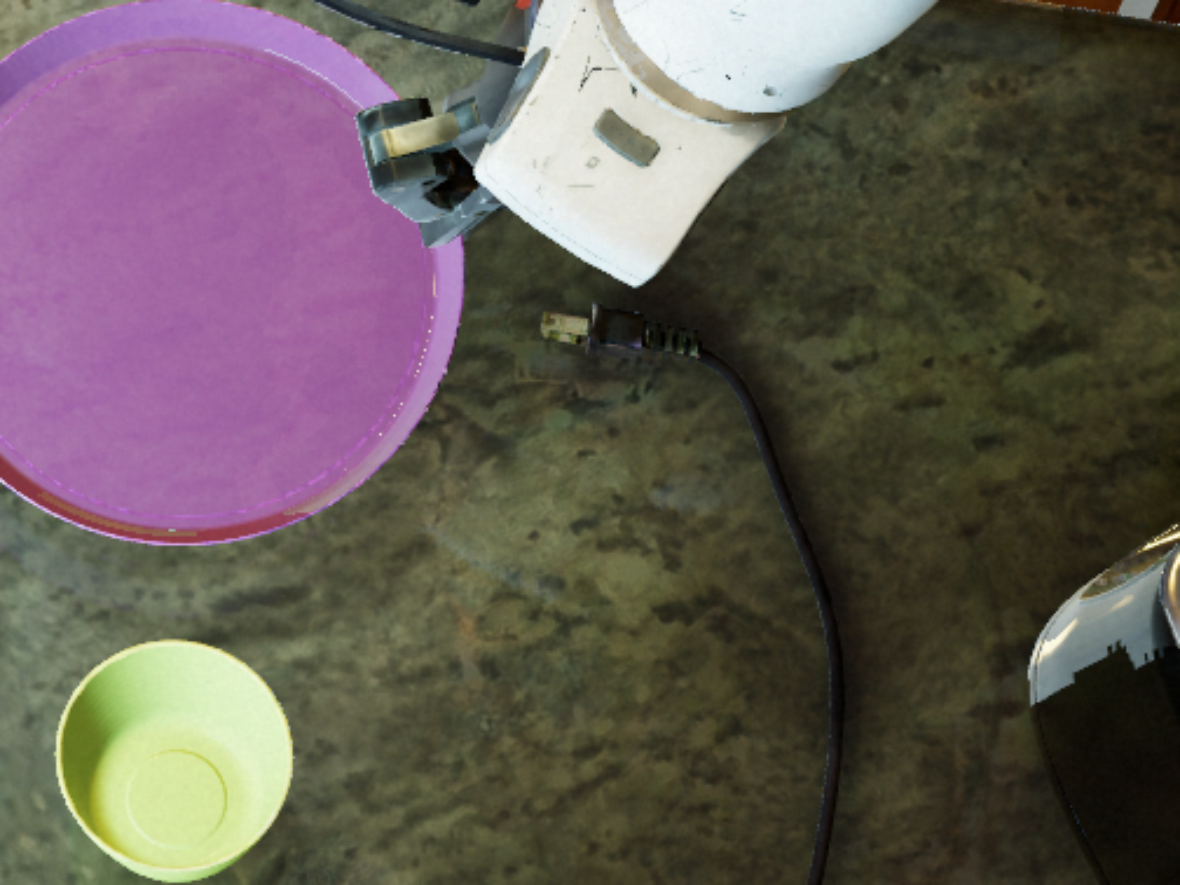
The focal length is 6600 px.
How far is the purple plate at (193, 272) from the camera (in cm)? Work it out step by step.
True size: about 18.4 cm
Edges: (62, 23), (291, 524)
Size in pixels = sqrt((291 - 62)^2 + (524 - 23)^2) = 551 px
Distance = focal length * true size / size in pixels = 6600 * 18.4 / 551 = 220.4 cm
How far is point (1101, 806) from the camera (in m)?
2.140
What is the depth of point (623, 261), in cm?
197.6
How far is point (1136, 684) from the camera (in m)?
2.062
